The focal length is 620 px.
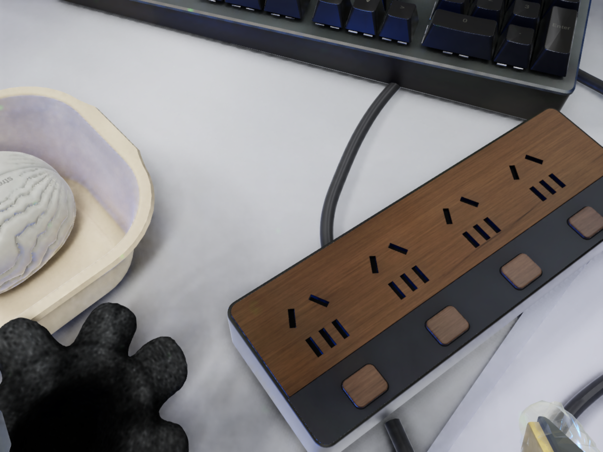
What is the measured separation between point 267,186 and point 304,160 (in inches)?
1.01

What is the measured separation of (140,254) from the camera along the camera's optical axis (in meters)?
0.299

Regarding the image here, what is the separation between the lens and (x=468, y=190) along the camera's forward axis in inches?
10.94

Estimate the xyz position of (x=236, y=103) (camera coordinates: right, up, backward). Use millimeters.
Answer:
(-37, 70, -350)

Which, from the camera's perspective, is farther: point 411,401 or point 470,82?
point 470,82

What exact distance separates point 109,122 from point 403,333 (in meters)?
0.158

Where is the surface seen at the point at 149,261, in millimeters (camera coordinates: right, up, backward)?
(-73, -17, -297)

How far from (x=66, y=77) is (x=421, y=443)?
27.5cm

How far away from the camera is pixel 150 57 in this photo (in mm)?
368

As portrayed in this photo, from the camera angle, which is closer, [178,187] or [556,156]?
[556,156]

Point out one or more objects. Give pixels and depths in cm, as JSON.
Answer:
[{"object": "black cable", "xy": [397, 427], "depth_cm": 25.1}, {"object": "rectangular box", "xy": [418, 308], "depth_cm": 24.7}]

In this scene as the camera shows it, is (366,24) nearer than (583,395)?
No

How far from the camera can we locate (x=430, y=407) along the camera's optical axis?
263mm

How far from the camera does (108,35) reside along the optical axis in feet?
1.236

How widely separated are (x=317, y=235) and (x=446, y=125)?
0.337 ft

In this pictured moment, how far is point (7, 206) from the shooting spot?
25.9 centimetres

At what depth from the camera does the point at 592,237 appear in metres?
0.267

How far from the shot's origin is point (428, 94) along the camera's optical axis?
13.92 inches
